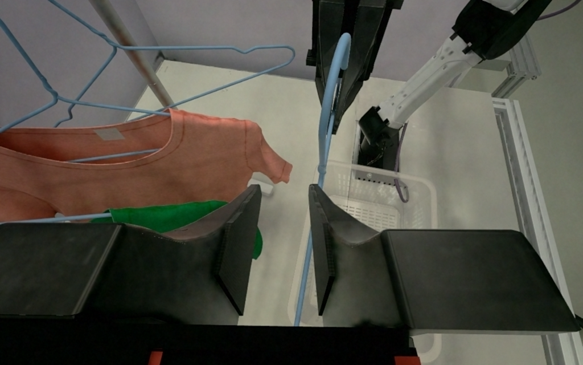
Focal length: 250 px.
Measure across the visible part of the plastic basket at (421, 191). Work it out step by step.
Physical span: about 15.3 cm
Edges: (376, 229), (387, 169)
Span in the image = sqrt((387 - 376)^2 + (229 - 169)^2) = 61 px
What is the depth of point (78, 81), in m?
0.645
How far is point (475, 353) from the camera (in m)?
0.499
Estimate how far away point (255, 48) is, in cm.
34.7
